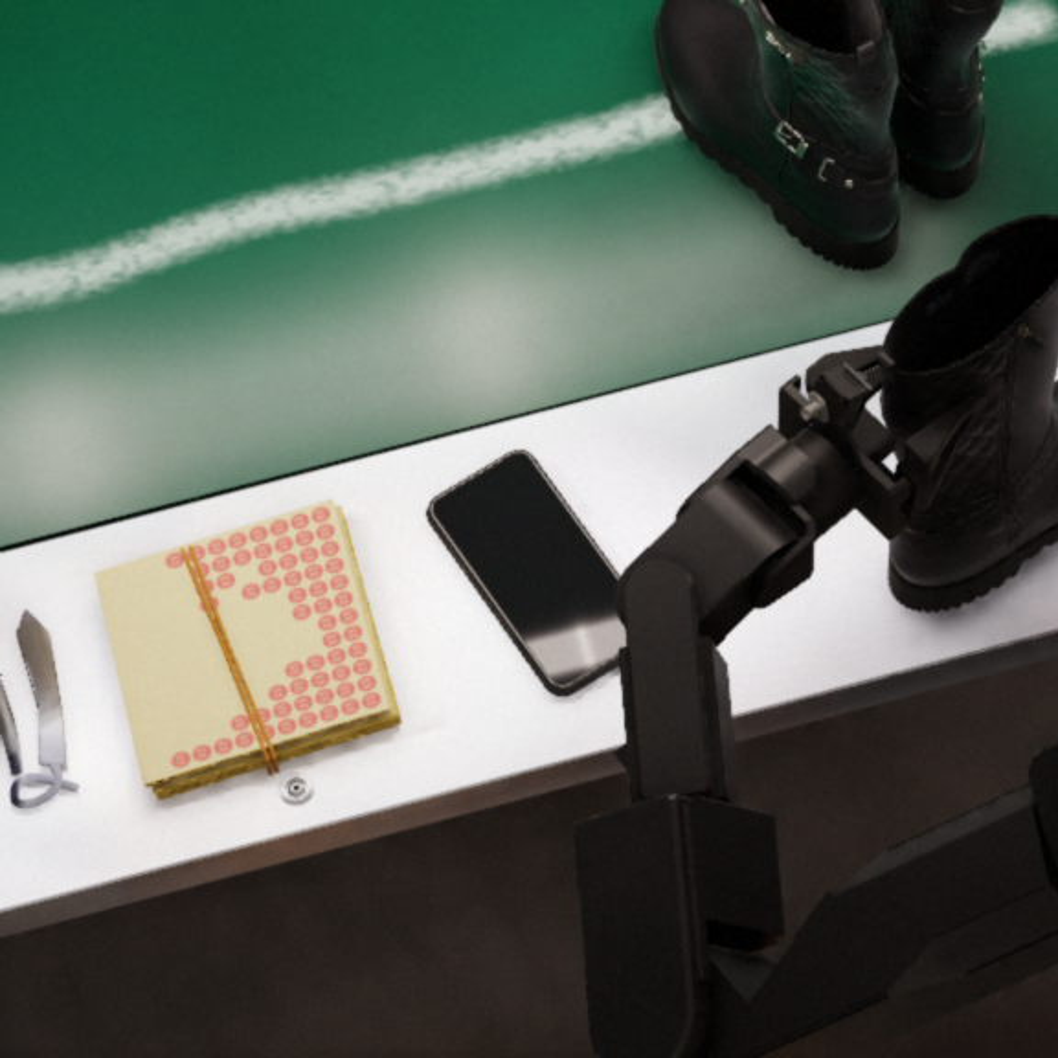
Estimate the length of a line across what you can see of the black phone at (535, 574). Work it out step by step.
Physical span ~ 8.1 cm
Edges: (488, 608), (591, 536)
Span in pixels = sqrt((591 - 488)**2 + (608 - 536)**2) = 126 px
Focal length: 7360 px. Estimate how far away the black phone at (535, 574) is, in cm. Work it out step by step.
Distance from the camera = focal length * physical span / span in pixels = 7360 * 8.1 / 126 = 473.1 cm
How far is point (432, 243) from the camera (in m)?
4.839
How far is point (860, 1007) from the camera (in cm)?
423.2
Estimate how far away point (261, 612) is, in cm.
467.7
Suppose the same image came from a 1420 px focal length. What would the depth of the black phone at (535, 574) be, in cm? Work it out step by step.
Distance from the camera = focal length * physical span / span in pixels = 1420 * 8.1 / 126 = 91.3 cm
